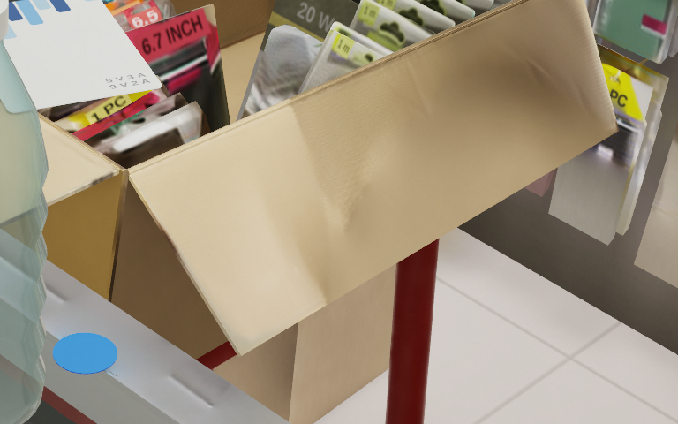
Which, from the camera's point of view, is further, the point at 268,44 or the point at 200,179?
the point at 268,44

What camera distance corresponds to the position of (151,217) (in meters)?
1.43

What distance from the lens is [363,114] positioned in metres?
1.52

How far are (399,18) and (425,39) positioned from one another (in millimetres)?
70

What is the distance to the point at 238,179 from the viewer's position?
1.44m

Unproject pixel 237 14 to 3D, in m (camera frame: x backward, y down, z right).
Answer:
(-1.921, -0.175, -0.090)

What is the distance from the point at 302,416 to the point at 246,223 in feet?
3.67

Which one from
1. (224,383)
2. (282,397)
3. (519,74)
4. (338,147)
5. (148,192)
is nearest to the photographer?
(224,383)

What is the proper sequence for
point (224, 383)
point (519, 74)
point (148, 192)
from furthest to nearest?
1. point (519, 74)
2. point (148, 192)
3. point (224, 383)

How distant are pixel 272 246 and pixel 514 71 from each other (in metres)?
0.29

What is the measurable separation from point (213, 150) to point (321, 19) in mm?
313

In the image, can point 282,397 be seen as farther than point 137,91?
Yes

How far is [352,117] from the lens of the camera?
151.6 centimetres

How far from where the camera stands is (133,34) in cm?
159.5

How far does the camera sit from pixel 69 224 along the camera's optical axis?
1.44 metres

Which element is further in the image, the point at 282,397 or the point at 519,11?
the point at 282,397

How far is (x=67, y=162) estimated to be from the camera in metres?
1.39

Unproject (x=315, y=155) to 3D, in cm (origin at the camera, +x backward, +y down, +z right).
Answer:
(-148.5, -3.8, -1.6)

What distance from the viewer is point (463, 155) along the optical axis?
1.58 meters

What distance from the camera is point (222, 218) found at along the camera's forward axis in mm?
1421

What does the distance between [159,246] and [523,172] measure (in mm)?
309

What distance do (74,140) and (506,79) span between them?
0.37m

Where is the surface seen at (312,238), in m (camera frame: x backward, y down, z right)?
(-1.462, 0.018, -0.018)
